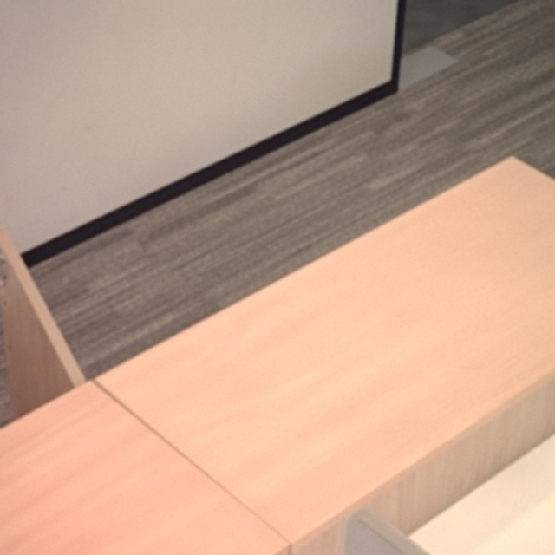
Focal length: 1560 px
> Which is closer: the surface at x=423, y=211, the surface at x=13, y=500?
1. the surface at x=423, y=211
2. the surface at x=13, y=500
2.
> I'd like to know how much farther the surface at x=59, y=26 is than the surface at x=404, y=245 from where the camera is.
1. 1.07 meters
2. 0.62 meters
1.
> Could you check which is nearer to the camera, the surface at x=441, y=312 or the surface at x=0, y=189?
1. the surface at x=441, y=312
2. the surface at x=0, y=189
1.
